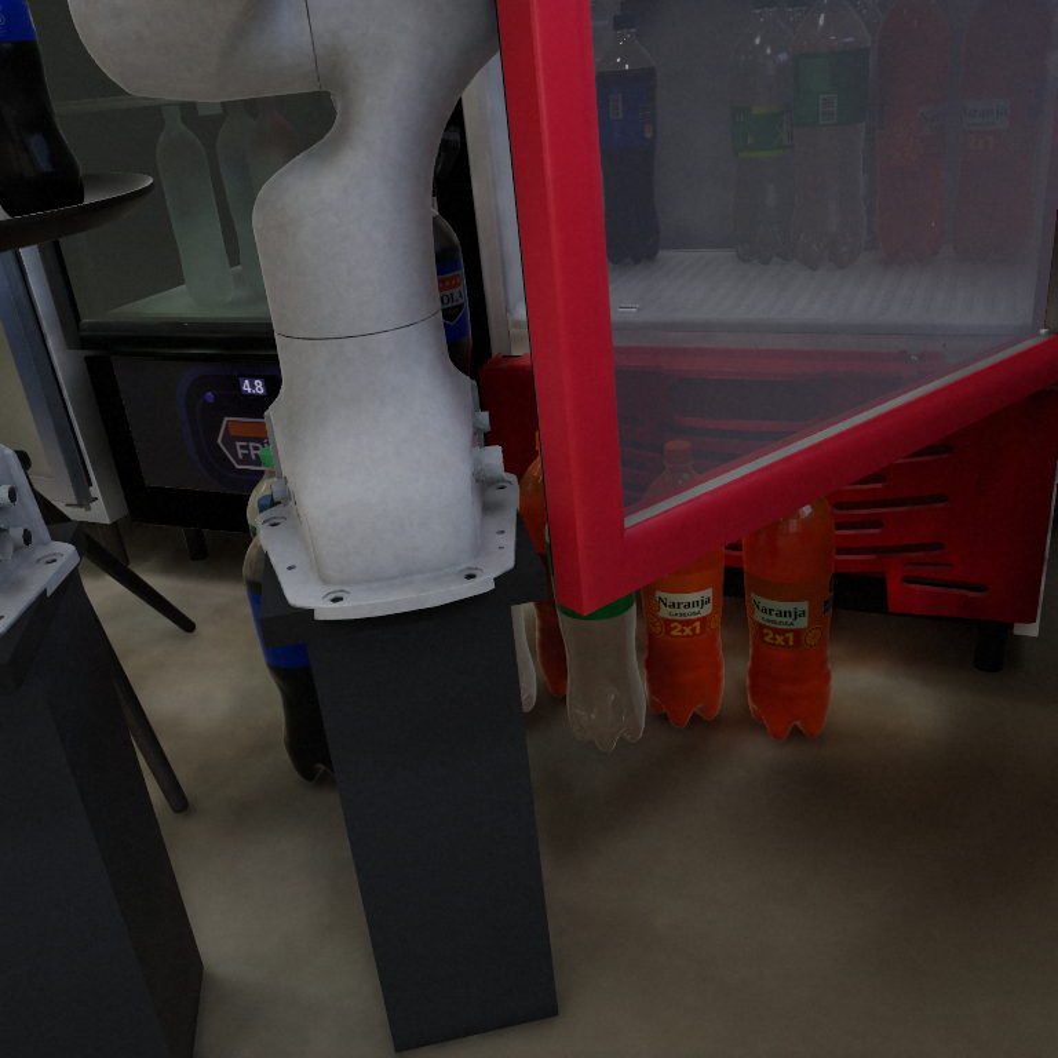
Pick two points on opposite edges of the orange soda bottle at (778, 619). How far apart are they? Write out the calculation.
Real size: about 8.7 cm
Edges: (748, 619), (830, 619)
Apparent size = 830 - 748 = 82 px
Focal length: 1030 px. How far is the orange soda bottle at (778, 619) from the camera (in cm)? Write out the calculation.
Distance from the camera = focal length * real size / apparent size = 1030 * 8.7 / 82 = 109.3 cm
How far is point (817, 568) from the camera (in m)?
1.077
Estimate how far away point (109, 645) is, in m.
1.173
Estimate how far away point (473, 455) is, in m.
0.663
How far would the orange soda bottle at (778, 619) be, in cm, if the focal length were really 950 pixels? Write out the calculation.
Distance from the camera = focal length * real size / apparent size = 950 * 8.7 / 82 = 100.8 cm
